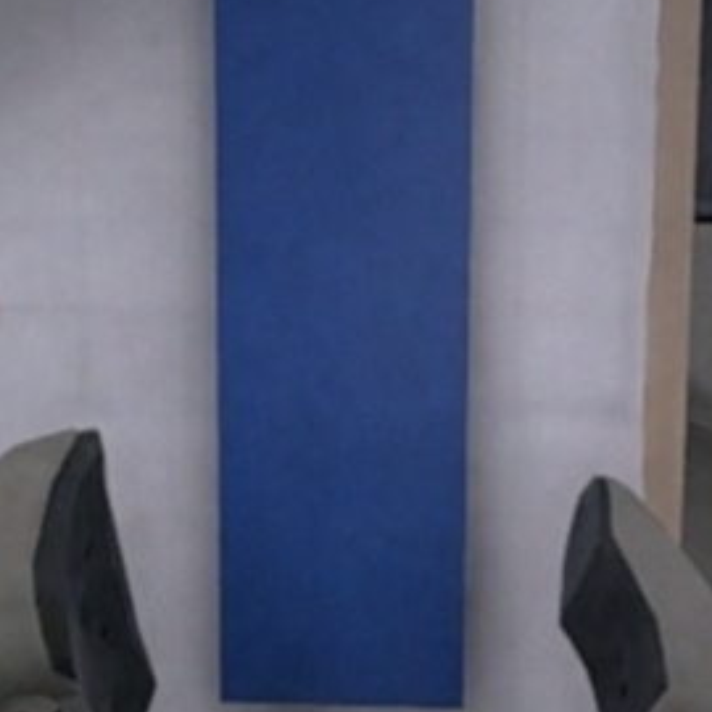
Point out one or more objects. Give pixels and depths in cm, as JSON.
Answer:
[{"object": "blue rectangular block", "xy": [315, 386], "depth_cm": 13.7}]

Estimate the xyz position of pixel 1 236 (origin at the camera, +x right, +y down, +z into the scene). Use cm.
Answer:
(-7.9, -2.6, 14.8)

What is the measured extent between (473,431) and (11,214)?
0.112 meters

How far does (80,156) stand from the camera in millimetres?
149

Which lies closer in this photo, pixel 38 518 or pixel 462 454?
pixel 38 518

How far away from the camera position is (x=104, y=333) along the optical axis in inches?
5.88

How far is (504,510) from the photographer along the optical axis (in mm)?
153

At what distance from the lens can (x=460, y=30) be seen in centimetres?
13.8

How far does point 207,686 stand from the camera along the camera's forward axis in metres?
0.150

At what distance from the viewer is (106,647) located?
3.55 inches

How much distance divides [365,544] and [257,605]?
2.5 cm

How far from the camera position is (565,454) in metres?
0.153

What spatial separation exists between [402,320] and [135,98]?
0.248 feet

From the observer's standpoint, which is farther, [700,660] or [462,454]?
[462,454]

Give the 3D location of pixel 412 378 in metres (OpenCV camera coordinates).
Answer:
(0.010, 0.005, 0.137)

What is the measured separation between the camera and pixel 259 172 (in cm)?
13.6

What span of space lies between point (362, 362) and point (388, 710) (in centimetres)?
8.0
